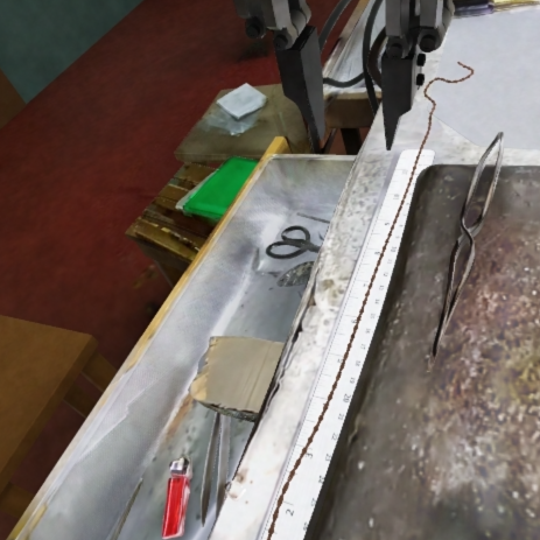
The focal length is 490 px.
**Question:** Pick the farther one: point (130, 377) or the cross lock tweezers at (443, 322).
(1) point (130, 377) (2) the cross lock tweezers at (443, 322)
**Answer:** 1

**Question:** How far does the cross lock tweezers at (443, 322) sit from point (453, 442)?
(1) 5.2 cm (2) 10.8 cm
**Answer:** 1

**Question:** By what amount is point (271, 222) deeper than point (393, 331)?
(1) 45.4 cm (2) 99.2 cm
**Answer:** 1

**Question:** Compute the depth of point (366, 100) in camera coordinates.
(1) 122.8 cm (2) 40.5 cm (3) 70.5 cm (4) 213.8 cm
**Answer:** 3

